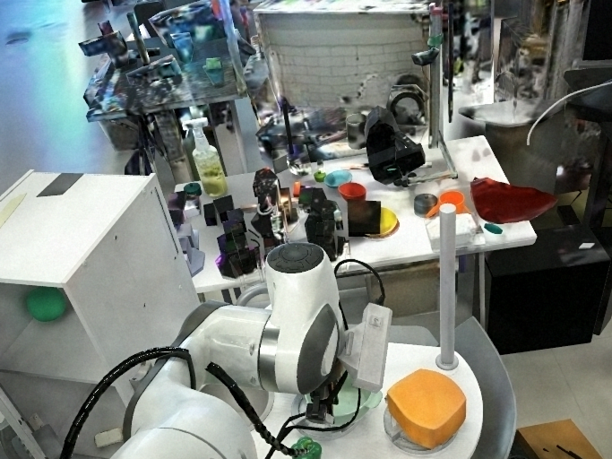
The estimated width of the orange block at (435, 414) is 117 mm.
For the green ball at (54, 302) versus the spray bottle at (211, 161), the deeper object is the spray bottle.
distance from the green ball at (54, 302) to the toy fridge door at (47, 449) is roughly 254 mm
